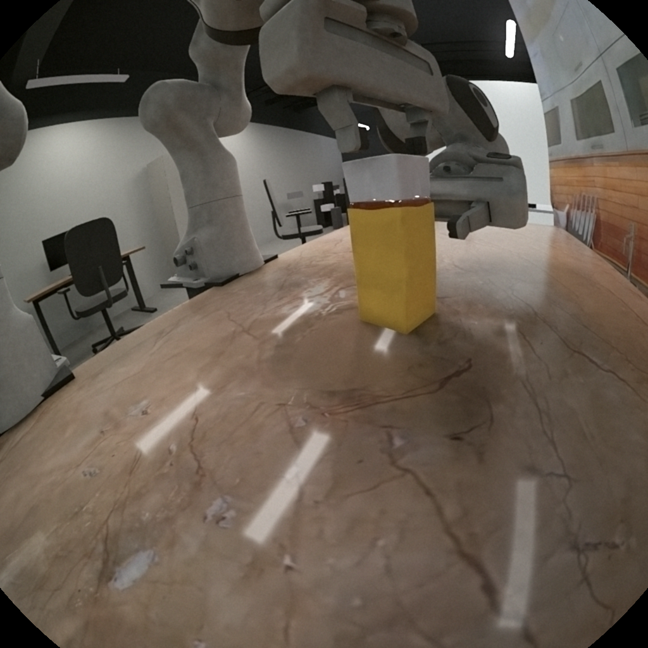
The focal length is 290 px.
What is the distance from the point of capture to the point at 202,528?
0.335 feet

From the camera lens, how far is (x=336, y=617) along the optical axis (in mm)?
64

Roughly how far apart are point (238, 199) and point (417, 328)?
15.74 inches

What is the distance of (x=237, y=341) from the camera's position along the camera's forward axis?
26.9 cm

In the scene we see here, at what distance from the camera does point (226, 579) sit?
0.08 meters

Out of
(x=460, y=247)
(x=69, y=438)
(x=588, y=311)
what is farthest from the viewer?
(x=460, y=247)

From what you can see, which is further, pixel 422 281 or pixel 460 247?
pixel 460 247

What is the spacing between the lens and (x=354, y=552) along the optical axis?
0.09 metres

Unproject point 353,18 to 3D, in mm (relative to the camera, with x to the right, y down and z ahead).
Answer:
(20, -211, 118)

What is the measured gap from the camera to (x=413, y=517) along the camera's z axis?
3.89 inches

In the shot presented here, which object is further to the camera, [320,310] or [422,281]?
[320,310]

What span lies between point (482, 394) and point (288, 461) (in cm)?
12.1

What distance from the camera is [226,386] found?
20.4 centimetres

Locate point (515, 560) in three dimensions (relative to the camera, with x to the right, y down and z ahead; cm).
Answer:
(7.4, 9.2, 6.7)

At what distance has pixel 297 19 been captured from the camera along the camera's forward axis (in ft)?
0.32

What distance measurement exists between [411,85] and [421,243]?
141 mm

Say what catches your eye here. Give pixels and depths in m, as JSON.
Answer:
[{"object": "yellow jar", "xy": [396, 269], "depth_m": 0.216}]

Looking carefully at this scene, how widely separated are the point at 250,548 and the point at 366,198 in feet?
0.77
